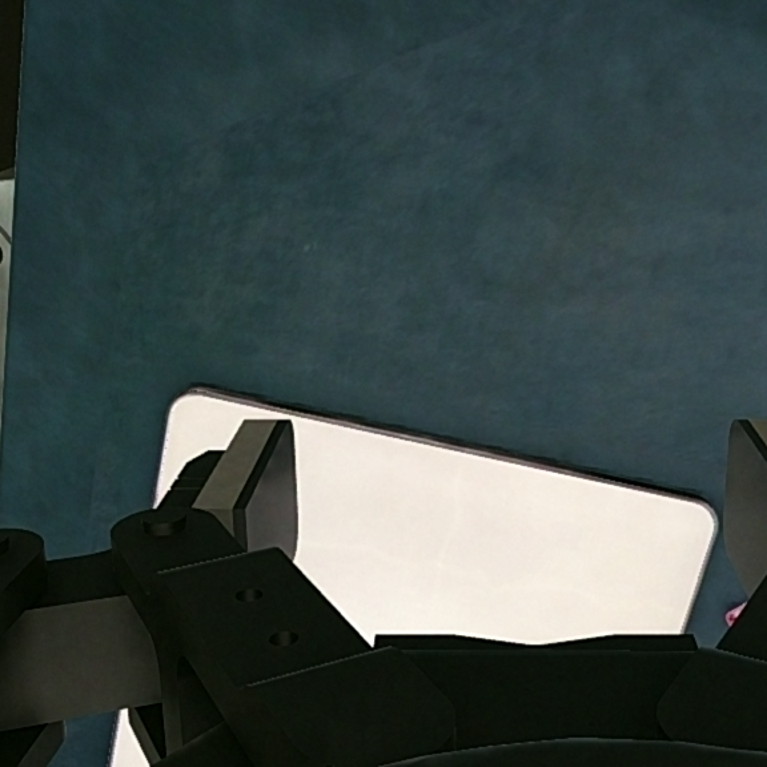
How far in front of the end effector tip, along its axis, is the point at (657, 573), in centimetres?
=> ~25.6 cm
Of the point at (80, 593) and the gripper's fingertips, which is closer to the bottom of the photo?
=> The point at (80, 593)
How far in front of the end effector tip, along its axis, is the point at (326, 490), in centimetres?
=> ~25.7 cm
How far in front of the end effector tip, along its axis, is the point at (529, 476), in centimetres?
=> ~25.6 cm
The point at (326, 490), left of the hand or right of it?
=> Left
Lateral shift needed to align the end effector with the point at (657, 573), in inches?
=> Right 2.7 in
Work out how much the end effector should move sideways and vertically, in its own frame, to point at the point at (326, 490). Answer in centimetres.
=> Left 6.2 cm; down 10.8 cm
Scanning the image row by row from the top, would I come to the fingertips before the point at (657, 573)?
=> Yes
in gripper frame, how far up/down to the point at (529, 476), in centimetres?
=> Down 10.1 cm
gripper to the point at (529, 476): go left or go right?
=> Right
